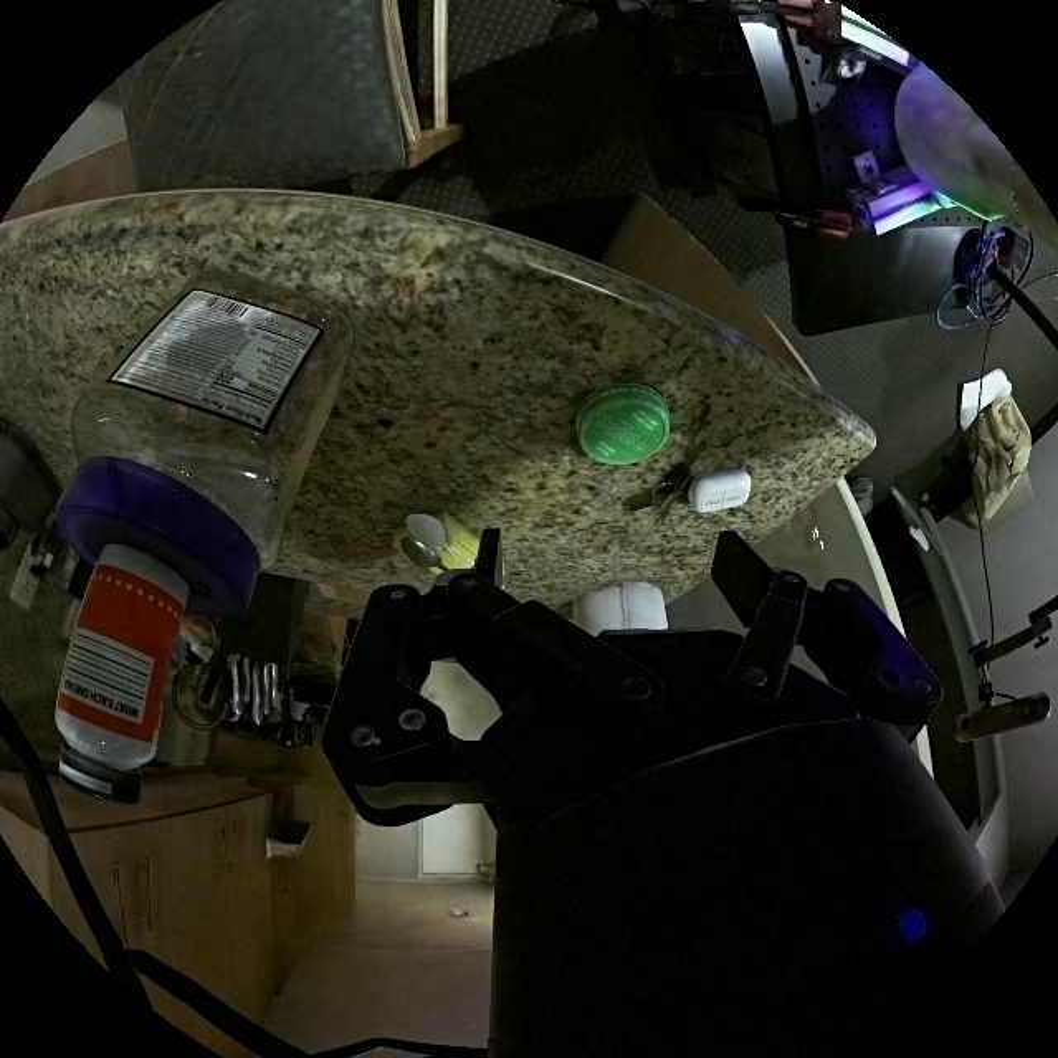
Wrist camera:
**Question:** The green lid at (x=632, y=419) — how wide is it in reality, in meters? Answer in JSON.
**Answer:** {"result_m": 0.070}

